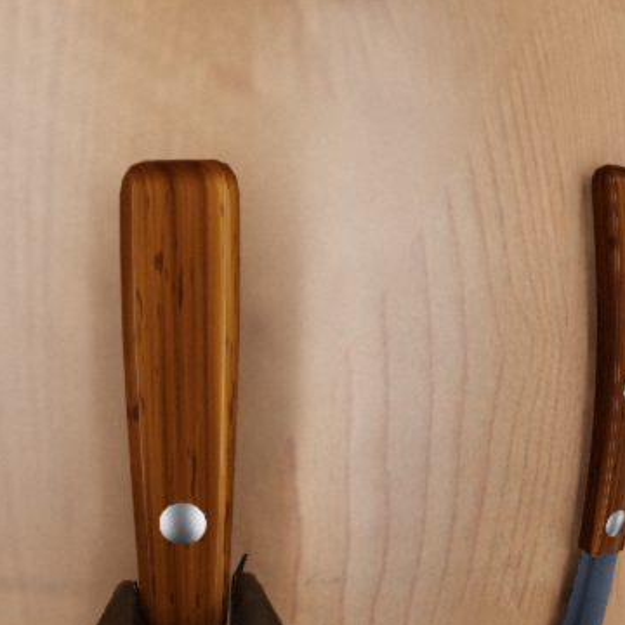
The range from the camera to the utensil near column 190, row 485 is 8.1 cm.
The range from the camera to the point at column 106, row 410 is 11.6 cm.
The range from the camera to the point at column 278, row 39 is 12.1 cm.
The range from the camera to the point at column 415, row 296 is 12.8 cm.
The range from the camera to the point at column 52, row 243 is 11.3 cm.
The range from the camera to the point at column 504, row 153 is 13.1 cm.
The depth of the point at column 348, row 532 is 12.6 cm.
